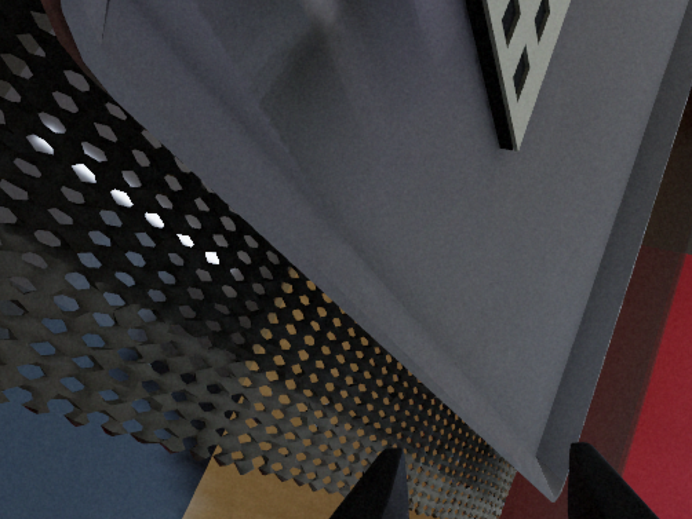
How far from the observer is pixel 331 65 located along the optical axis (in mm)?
100

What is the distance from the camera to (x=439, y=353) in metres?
0.147

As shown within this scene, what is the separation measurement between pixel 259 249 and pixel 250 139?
4.0 centimetres

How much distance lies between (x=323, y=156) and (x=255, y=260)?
3.0cm

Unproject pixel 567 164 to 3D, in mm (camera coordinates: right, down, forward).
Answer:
(65, -28, 200)

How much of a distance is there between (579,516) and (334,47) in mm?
73

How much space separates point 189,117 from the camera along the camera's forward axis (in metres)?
0.071

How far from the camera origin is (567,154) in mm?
198

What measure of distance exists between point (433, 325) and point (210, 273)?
4.9 centimetres

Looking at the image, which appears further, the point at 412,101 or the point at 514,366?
the point at 514,366

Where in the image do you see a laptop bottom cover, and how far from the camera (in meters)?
(268, 7), 0.087 meters

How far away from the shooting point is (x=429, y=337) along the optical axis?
14.4 cm

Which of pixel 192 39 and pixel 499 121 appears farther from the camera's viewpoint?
pixel 499 121

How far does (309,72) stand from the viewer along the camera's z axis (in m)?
0.096

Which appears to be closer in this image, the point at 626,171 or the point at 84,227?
the point at 84,227

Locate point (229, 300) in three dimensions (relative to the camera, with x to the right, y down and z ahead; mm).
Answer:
(-18, 7, 123)

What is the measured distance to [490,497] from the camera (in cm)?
25.1

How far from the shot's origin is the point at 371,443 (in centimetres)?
17.2
